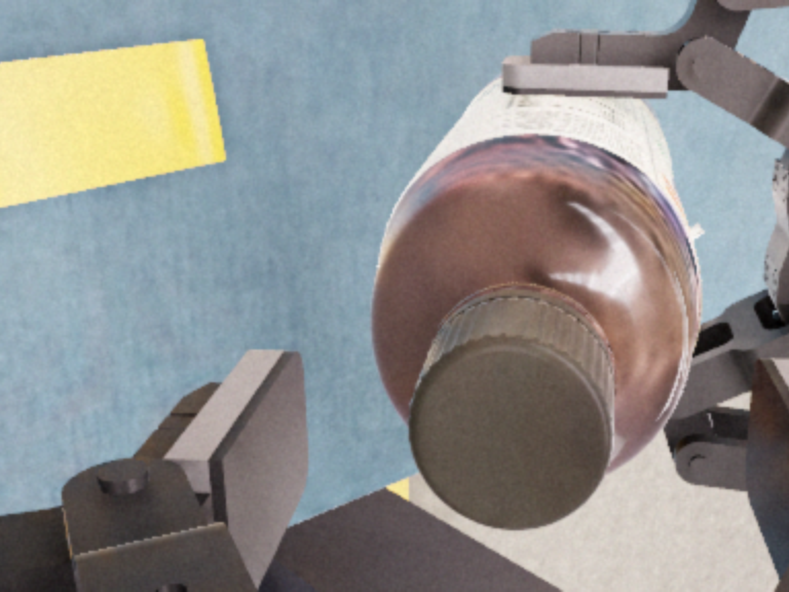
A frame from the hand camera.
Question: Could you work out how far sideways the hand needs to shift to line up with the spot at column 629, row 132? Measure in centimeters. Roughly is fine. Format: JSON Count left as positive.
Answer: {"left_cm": -2}

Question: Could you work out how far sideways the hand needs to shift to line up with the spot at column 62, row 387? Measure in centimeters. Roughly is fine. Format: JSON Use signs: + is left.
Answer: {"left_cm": 17}

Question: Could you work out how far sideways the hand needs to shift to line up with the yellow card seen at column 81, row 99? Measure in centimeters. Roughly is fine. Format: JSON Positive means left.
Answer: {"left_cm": 15}

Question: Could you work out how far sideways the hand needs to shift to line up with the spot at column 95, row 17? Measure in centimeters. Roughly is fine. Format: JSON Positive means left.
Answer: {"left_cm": 15}

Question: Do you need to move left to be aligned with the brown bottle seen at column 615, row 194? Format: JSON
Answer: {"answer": false}

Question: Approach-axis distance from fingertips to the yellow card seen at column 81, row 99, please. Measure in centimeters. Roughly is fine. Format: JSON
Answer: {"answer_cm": 21}

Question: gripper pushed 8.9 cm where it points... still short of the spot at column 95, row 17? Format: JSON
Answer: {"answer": true}

